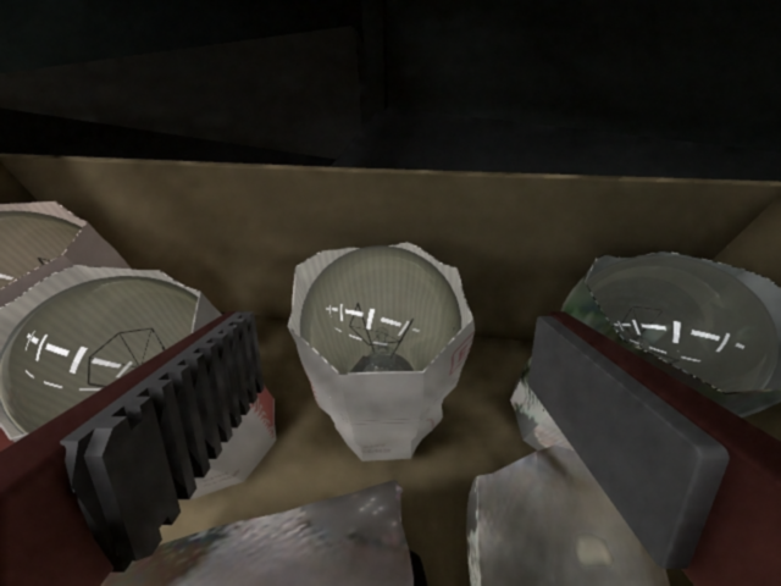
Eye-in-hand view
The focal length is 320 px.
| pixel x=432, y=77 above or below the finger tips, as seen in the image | above |
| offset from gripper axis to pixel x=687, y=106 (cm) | 28.7 right; 11.9 up |
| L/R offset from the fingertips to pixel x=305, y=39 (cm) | 10.2 left |
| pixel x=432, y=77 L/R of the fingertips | right |
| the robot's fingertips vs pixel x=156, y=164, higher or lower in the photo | lower |
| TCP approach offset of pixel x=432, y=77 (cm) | 34.1 |
